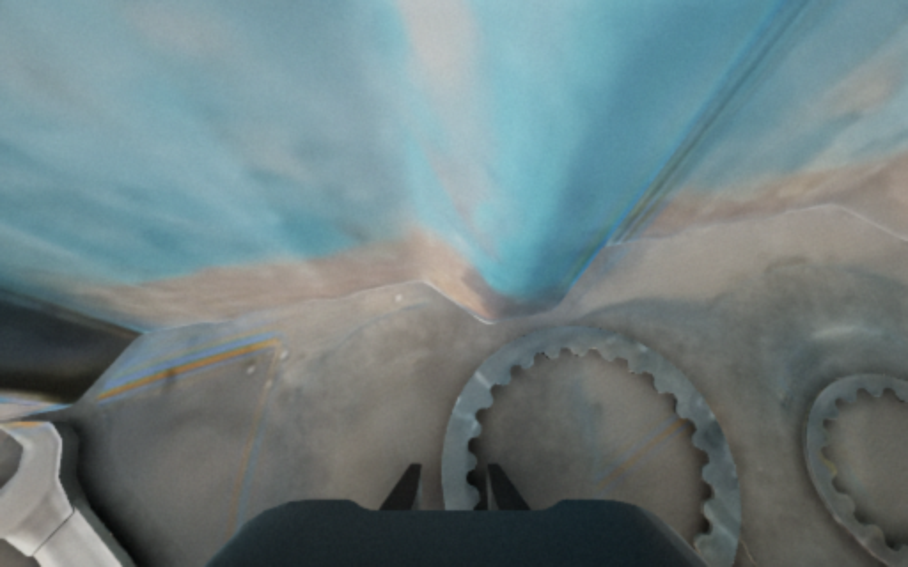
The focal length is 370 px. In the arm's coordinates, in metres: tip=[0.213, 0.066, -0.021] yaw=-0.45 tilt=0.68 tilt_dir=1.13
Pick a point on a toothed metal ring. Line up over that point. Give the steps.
Toothed metal ring: at (720, 481)
Where the gripper would land: (454, 471)
Offset right in the image: about 0.106 m
Offset up in the image: about -0.002 m
Image right, in the arm's axes = (cos(yaw), sin(yaw)) = (cos(-0.45), sin(-0.45)) = (0.900, -0.435)
Image up, in the arm's axes = (-sin(yaw), cos(yaw)) = (0.435, 0.900)
Move = offset right * image right + offset up * image up = 0.106 * (0.900, -0.435) + (-0.002) * (0.435, 0.900) = (0.095, -0.048) m
New position = tip + move = (0.213, 0.066) + (0.095, -0.048) = (0.308, 0.018) m
Length of the move = sqrt(0.095^2 + (-0.048)^2) = 0.106 m
Lined up before moving (within 0.02 m)? 0.106 >= 0.02, so no
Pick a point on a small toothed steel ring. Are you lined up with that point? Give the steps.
Small toothed steel ring: at (813, 431)
Where the gripper would land: (454, 471)
Offset right in the image: about 0.149 m
Offset up in the image: about 0.016 m
Image right, in the arm's axes = (cos(yaw), sin(yaw)) = (cos(-0.45), sin(-0.45)) = (0.900, -0.435)
Image up, in the arm's axes = (-sin(yaw), cos(yaw)) = (0.435, 0.900)
Move = offset right * image right + offset up * image up = 0.149 * (0.900, -0.435) + 0.016 * (0.435, 0.900) = (0.141, -0.050) m
New position = tip + move = (0.213, 0.066) + (0.141, -0.050) = (0.354, 0.016) m
Length of the move = sqrt(0.141^2 + (-0.050)^2) = 0.150 m
Lined up (within 0.02 m)? 0.150 >= 0.02, so no
